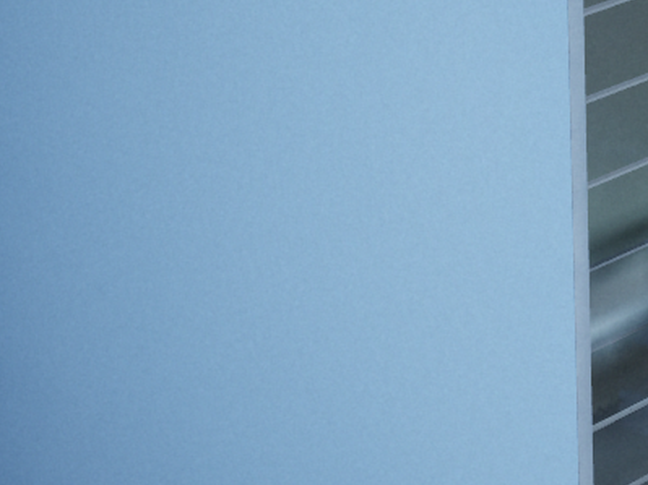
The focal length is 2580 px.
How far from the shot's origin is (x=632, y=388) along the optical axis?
3.117 m

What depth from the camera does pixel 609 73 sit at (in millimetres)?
2949

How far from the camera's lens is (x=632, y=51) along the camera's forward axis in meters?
2.969

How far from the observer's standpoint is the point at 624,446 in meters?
3.132

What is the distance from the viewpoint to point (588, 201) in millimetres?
2976

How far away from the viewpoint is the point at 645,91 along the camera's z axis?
3.003 metres
